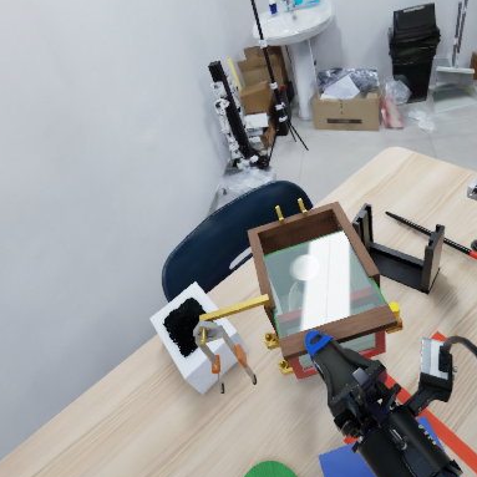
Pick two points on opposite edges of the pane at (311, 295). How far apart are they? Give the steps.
Actual span ≈ 12.3 cm
Endpoints: (275, 307), (369, 277)
Apparent span = √((369 - 275)² + (307 - 277)²) = 99 px
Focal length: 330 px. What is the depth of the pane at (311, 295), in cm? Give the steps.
Depth = focal length · actual span / apparent span = 330 · 12.3 / 99 = 41.0 cm
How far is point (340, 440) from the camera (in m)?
0.489
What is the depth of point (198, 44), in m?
2.002
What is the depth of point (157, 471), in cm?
52.1
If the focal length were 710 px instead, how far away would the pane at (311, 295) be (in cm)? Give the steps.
Depth = focal length · actual span / apparent span = 710 · 12.3 / 99 = 88.2 cm
